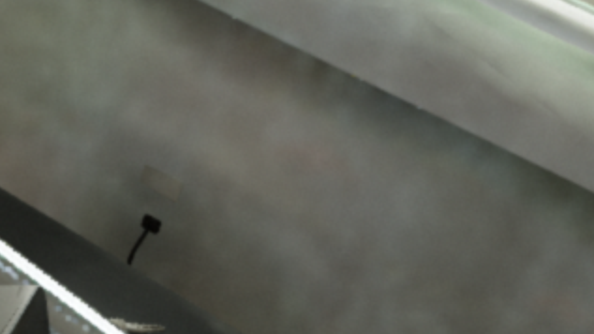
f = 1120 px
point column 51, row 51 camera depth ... 136 cm
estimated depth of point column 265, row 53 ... 127 cm
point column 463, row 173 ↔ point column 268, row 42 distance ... 26 cm
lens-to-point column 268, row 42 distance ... 126 cm
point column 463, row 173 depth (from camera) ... 123 cm
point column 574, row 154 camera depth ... 117 cm
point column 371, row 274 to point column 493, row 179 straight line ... 19 cm
